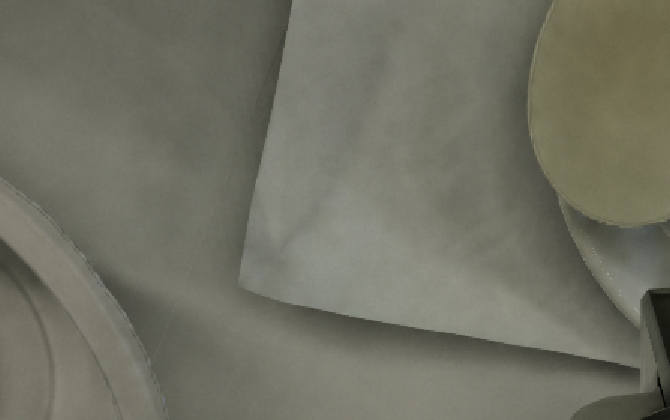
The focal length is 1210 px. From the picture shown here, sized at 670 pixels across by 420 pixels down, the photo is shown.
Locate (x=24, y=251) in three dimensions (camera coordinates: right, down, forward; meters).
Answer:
(-0.049, 0.006, 0.200)

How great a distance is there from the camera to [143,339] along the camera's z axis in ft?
0.868

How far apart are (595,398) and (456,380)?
30mm

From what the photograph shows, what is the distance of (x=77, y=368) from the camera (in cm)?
26.4

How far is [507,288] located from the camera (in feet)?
0.794

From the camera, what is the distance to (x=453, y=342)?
10.11 inches

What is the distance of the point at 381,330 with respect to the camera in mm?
258

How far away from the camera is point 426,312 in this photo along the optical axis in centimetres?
24.1

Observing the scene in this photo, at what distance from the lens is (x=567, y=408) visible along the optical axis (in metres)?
0.259

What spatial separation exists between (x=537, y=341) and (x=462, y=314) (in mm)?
16

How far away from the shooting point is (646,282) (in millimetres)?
229

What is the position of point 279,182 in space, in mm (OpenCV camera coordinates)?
(-10, -5, 229)
